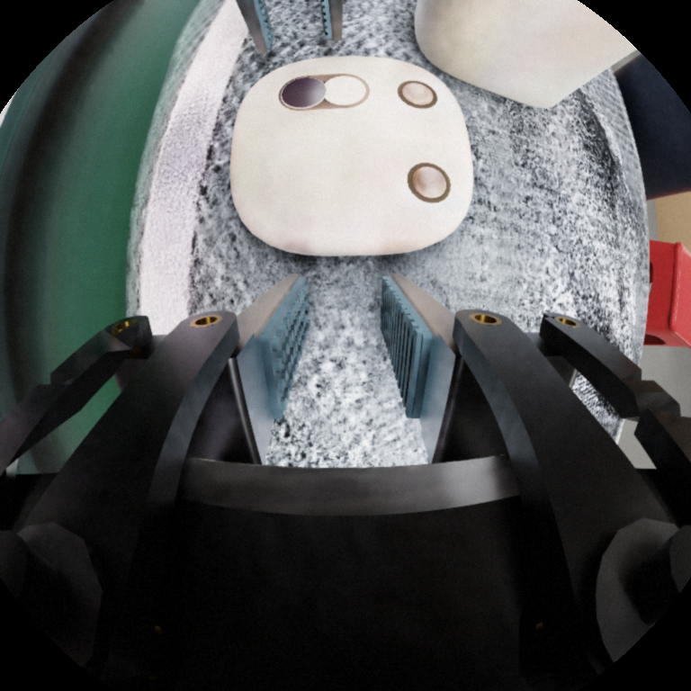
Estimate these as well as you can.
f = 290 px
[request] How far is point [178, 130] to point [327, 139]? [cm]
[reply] 10cm.
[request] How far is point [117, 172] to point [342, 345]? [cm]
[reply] 21cm.
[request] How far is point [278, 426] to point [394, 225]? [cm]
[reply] 11cm.
